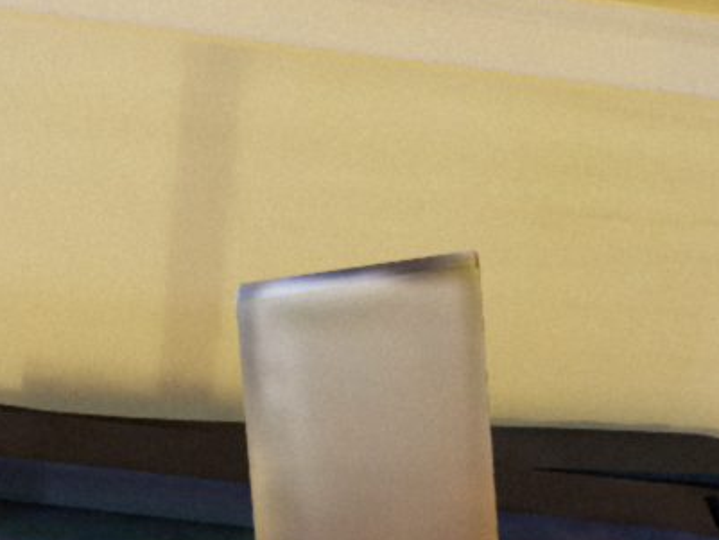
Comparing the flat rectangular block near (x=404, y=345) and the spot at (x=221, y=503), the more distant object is the spot at (x=221, y=503).
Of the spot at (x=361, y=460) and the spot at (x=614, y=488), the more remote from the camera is the spot at (x=614, y=488).
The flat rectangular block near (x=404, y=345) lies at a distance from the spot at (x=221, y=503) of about 17.6 cm.
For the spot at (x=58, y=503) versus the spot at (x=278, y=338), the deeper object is the spot at (x=58, y=503).
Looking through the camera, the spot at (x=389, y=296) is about 12.1 cm away.
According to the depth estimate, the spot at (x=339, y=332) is 12.3 cm from the camera.
